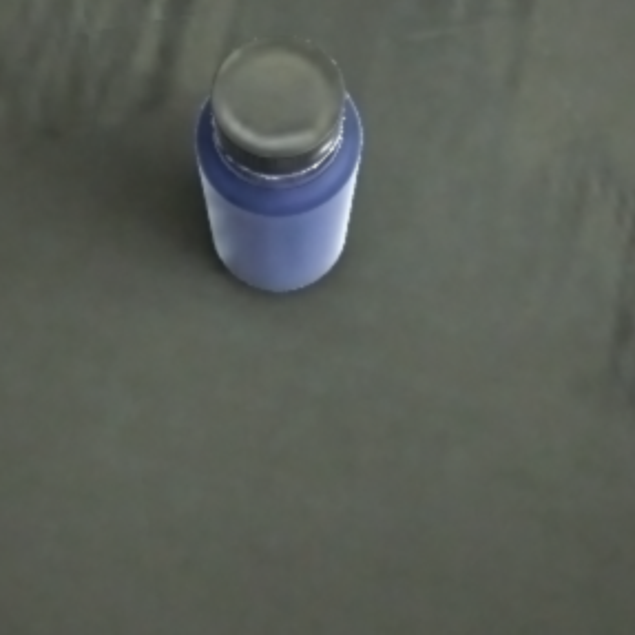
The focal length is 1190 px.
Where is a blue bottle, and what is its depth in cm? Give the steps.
Pixel: (264, 116)
Edge pixels: (201, 178), (360, 146)
Apparent size = √((360 - 201)² + (178 - 146)²) = 162 px
Actual size ≈ 8.6 cm
Depth = focal length × actual size / apparent size = 1190 × 8.6 / 162 = 63.2 cm
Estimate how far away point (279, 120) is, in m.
0.587
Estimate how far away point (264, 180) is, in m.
0.613
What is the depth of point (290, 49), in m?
0.597
